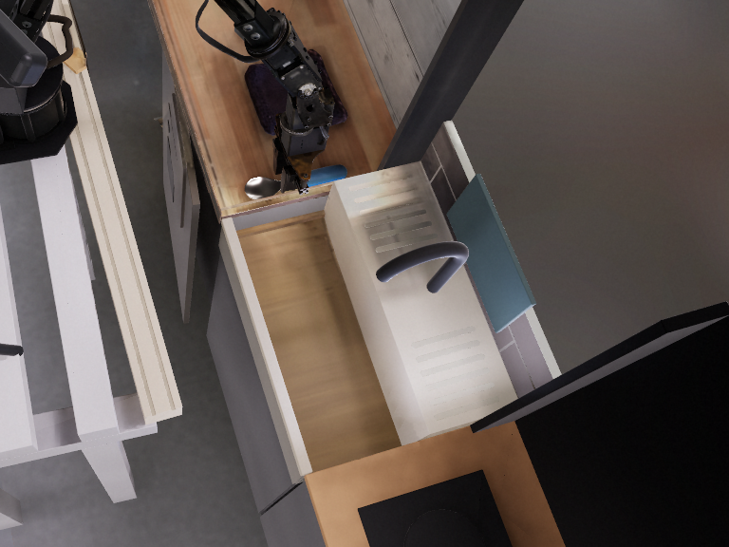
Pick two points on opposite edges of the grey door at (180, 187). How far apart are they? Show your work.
Real size ≈ 32.2 cm
Endpoints: (162, 57), (193, 276)
Size in the image = sqrt((193 - 162)^2 + (276 - 57)^2) = 221 px
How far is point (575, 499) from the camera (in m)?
0.868
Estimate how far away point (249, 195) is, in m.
1.014
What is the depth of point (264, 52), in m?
0.807
